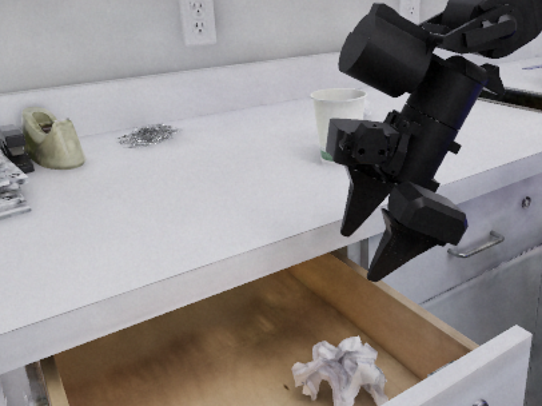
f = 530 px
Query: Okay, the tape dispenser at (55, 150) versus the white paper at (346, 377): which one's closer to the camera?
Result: the white paper
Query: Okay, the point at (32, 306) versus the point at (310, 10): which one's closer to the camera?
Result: the point at (32, 306)
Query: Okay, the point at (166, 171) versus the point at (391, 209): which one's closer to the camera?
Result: the point at (391, 209)
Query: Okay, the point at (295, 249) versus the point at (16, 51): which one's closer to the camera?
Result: the point at (295, 249)
